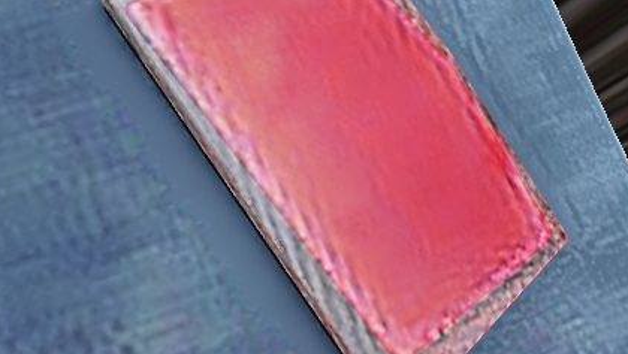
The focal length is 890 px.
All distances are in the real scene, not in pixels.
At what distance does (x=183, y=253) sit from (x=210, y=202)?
0.015 metres

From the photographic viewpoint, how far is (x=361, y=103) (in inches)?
9.34

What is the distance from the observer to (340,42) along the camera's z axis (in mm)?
241

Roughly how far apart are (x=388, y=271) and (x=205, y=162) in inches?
2.07

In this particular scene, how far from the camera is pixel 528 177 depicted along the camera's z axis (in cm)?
25.4

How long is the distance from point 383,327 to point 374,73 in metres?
0.070

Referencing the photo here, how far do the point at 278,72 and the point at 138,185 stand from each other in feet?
0.153

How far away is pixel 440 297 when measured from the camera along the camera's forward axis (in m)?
0.227

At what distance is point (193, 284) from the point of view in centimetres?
20.8

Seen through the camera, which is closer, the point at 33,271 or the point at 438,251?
the point at 33,271

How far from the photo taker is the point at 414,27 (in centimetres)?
25.5

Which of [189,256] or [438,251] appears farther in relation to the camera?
[438,251]

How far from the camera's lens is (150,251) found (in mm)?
206

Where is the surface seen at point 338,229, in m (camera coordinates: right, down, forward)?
(0.006, 0.013, 0.221)

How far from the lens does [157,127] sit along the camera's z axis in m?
0.217

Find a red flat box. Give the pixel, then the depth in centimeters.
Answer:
[299,114], 22.8 centimeters

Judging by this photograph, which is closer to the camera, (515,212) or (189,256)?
(189,256)

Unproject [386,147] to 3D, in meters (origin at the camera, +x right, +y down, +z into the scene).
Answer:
(0.019, -0.008, 0.236)
